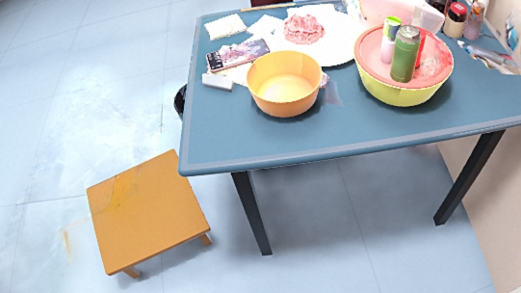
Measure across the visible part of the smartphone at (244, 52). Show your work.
Actual size ~ 16.8 cm
Edges: (208, 64), (268, 46)
Apparent size = sqrt((268 - 208)**2 + (64 - 46)**2) = 63 px
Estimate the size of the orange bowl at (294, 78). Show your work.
Actual size ~ 16.6 cm
Edges: (254, 98), (320, 65)
Apparent size = sqrt((320 - 254)**2 + (98 - 65)**2) = 74 px
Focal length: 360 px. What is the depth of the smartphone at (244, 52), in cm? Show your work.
Depth = focal length * actual size / apparent size = 360 * 16.8 / 63 = 96.0 cm
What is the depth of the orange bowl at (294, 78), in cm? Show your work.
Depth = focal length * actual size / apparent size = 360 * 16.6 / 74 = 80.8 cm
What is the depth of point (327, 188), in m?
1.48
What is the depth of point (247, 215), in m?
1.02
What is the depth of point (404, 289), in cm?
114.8
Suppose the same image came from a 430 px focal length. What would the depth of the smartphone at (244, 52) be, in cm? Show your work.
Depth = focal length * actual size / apparent size = 430 * 16.8 / 63 = 114.7 cm
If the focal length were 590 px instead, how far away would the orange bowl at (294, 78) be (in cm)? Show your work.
Depth = focal length * actual size / apparent size = 590 * 16.6 / 74 = 132.4 cm
